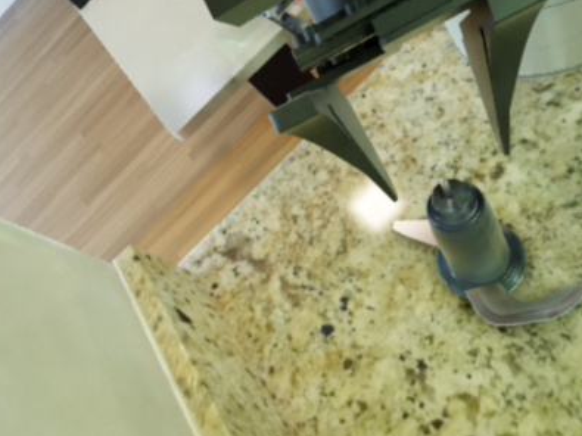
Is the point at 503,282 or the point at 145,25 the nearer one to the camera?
the point at 503,282

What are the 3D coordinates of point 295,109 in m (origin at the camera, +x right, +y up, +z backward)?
(0.002, 0.045, -0.202)

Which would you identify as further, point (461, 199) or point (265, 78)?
point (265, 78)

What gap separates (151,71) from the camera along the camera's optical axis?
764 mm

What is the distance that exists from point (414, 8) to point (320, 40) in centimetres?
3.7

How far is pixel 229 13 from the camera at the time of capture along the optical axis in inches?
6.05

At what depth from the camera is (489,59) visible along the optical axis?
21.2cm

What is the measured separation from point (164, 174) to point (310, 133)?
1848mm

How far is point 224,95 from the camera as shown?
2.229 ft

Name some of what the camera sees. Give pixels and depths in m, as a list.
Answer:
- food processor blade [467, 237]: 0.293 m

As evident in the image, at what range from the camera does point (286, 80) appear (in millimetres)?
876

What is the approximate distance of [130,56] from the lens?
0.81m

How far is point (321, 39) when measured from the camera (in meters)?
0.19

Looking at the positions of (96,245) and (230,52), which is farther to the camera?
(96,245)

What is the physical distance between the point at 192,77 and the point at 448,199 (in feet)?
1.73

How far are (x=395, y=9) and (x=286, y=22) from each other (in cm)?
45.9

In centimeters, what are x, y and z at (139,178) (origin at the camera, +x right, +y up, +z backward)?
(-64.7, 16.5, -205.5)

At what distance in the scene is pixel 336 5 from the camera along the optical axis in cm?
21.0
